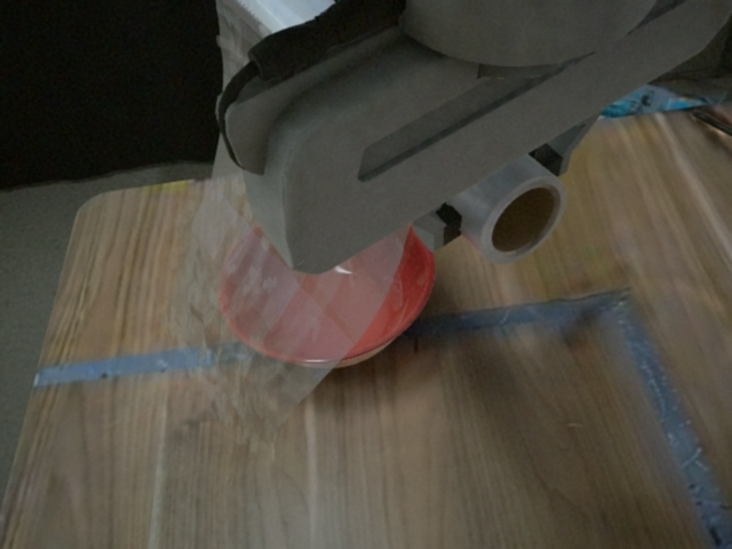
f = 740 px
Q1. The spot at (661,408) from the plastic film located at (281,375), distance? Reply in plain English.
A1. Straight line: 257 mm.

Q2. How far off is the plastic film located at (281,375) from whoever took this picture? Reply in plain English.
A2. About 464 mm from the camera.

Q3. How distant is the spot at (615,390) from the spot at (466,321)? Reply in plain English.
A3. Close to 119 mm.

